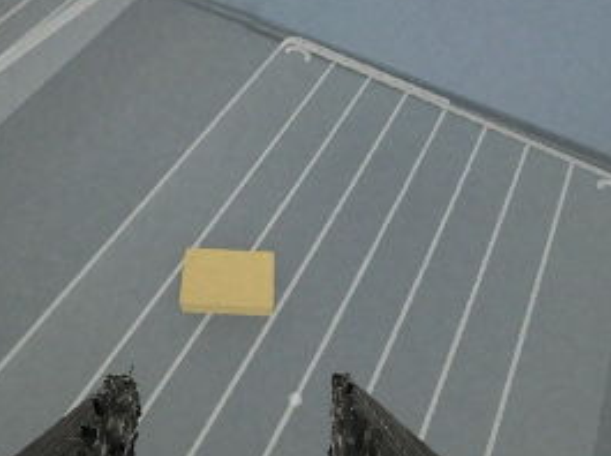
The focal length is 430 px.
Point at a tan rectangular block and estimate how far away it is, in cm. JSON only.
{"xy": [201, 277], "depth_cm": 14.9}
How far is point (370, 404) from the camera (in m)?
0.08
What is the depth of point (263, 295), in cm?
14.7
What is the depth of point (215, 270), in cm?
15.1
